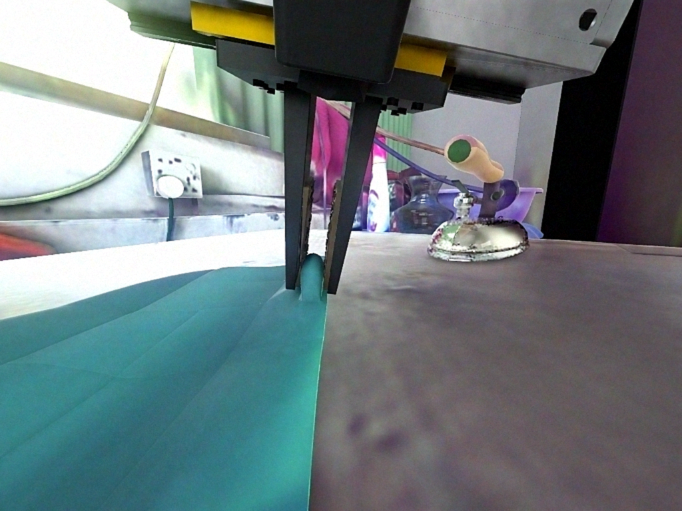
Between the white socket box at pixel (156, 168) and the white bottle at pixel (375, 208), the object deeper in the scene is the white bottle.
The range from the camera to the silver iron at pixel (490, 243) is two hundred eighty-two millimetres.
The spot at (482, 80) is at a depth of ninety-seven millimetres.
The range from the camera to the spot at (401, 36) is forty-seven millimetres.
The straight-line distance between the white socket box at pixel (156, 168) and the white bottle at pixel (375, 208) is five hundred five millimetres.
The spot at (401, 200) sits eight hundred twenty millimetres from the camera.
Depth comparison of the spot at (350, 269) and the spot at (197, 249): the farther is the spot at (197, 249).
